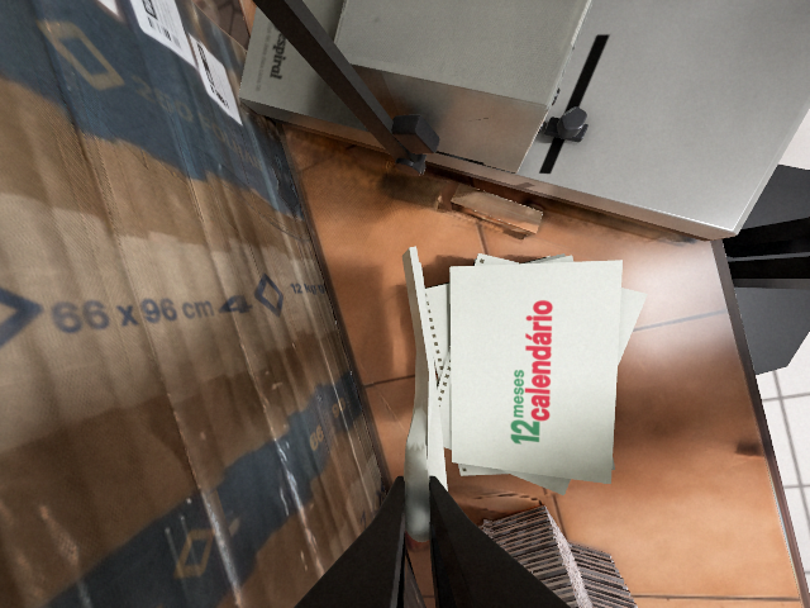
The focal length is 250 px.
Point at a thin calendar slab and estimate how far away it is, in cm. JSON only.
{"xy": [415, 466], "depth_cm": 9.1}
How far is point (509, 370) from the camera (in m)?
0.238
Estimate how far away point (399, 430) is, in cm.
33.5
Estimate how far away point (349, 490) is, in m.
0.282
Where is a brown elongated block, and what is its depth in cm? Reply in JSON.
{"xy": [515, 215], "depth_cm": 26.0}
